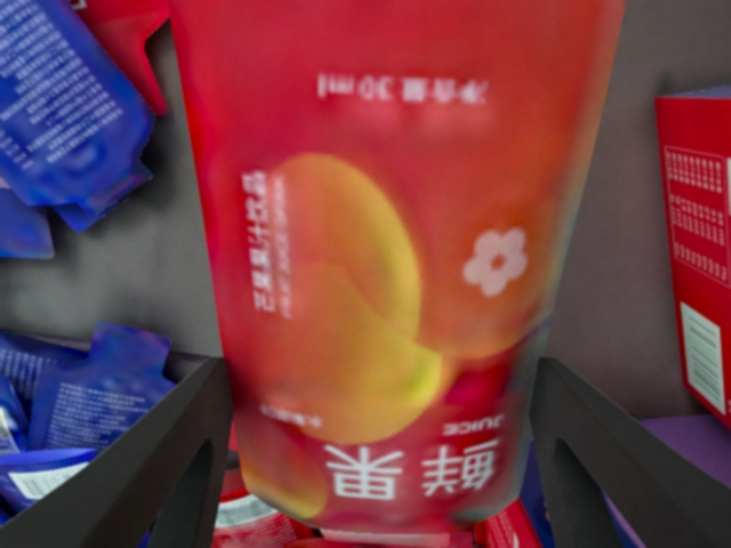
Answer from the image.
Checking: how far is the spot at (352,107) from my camera right now, in millimetres? Answer in a sentence.
Answer: The camera is 67 millimeters from the spot at (352,107).
So which is further, the spot at (653,292) or the spot at (179,138)? Tell me briefly.
Answer: Looks like the spot at (653,292).
the depth at the spot at (134,437), in millimetres? Answer in a sentence.
Answer: The spot at (134,437) sits about 67 millimeters away.
What distance is the spot at (441,501) from the camera at, in millimetres? Tell me briefly.
Answer: Roughly 106 millimeters from the viewpoint.
how far is the spot at (511,276) from the spot at (653,292) in real life
(Unit: millimetres) Tell me briefly.
Answer: Best guess: 185 millimeters.
I want to know how far the spot at (395,522) is from the camera. (Unit: millimetres) Tell me briefly.
Answer: 109 millimeters.
